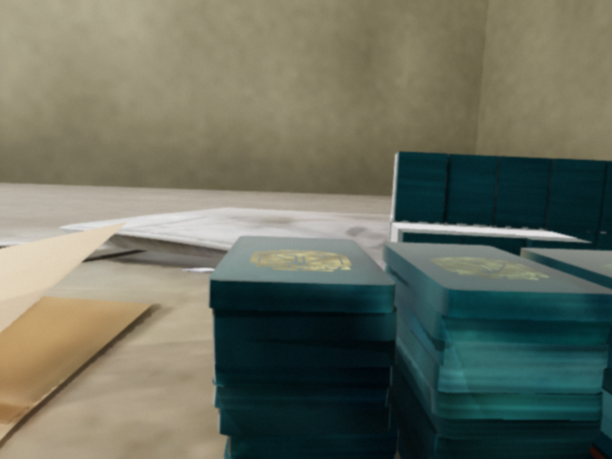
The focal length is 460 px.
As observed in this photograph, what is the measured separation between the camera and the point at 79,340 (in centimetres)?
27.8

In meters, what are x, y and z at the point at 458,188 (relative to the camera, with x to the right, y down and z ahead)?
(0.144, -0.038, 0.431)

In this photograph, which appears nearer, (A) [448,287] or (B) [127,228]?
(A) [448,287]

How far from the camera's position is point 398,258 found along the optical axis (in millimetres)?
175

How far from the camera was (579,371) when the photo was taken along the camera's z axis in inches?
5.08

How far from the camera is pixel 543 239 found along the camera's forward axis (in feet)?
1.114

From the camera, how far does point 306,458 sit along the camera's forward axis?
135 millimetres

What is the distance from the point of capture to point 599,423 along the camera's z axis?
13.5 cm

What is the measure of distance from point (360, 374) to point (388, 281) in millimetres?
27

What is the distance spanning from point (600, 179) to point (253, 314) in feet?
1.332

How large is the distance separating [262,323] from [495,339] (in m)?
0.065

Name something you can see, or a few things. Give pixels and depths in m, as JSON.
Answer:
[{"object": "dark teal block", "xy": [473, 186], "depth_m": 0.429}, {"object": "brown kraft paper sheet", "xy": [3, 305], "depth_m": 0.230}]

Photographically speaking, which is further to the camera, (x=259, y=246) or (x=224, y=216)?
(x=224, y=216)

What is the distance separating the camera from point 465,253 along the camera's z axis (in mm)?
183

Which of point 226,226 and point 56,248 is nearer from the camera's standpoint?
point 56,248

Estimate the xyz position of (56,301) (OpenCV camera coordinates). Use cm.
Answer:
(-18.5, 5.4, 35.5)

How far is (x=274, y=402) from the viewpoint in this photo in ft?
0.434
